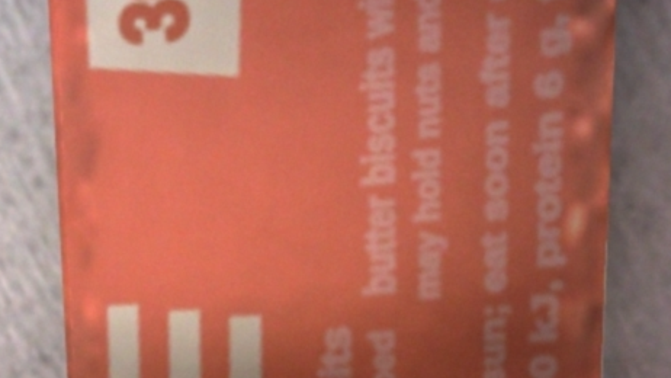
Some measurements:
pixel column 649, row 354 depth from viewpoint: 18.5 centimetres
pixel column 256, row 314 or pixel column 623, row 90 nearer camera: Pixel column 256, row 314
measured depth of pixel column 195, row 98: 14.8 centimetres
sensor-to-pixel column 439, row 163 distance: 14.1 centimetres
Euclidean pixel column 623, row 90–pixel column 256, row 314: 7.9 centimetres
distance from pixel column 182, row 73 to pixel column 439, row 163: 4.0 centimetres
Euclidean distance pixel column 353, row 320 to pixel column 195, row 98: 4.0 centimetres
